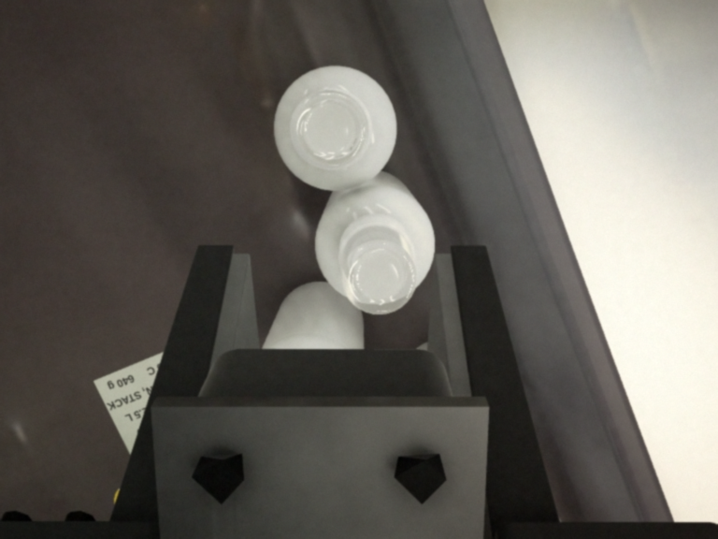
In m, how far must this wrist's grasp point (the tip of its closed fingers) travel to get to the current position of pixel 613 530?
0.073

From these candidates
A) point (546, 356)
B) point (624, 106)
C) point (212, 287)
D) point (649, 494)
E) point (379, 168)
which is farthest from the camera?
point (624, 106)

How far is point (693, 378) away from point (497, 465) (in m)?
0.299

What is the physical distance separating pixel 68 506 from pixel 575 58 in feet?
1.015

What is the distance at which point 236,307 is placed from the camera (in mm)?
137

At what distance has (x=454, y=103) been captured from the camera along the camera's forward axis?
0.988ft

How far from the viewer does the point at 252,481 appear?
6.6 cm

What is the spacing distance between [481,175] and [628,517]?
0.463 feet

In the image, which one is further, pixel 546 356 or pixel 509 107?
pixel 546 356

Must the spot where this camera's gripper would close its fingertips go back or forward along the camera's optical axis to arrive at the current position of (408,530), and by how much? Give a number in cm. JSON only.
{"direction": "back", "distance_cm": 9.0}

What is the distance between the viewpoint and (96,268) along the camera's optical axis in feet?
1.194

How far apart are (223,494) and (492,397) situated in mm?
63

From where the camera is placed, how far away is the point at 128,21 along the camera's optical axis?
1.133 feet

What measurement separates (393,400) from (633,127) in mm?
322

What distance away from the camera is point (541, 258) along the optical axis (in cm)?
27.8

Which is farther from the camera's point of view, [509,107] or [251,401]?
[509,107]

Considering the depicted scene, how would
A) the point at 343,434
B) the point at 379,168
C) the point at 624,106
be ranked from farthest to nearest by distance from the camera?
the point at 624,106 > the point at 379,168 > the point at 343,434

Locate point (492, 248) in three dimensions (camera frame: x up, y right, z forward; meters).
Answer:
(0.009, 0.055, 0.334)

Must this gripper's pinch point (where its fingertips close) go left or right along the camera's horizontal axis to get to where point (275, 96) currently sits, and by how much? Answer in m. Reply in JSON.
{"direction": "left", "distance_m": 0.033}

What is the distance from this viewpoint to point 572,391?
309 millimetres

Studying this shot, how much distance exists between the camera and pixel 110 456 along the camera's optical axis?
37.9 centimetres

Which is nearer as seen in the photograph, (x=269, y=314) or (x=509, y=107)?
(x=509, y=107)

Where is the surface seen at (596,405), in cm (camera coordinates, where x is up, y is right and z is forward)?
(-4.8, 8.4, 28.7)

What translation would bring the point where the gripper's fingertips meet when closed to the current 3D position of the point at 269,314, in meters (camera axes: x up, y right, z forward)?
(-0.014, -0.037, 0.210)

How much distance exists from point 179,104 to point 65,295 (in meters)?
0.100

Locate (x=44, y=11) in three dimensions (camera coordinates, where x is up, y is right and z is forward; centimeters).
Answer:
(10.9, -13.4, 34.5)

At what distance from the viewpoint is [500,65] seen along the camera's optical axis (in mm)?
265
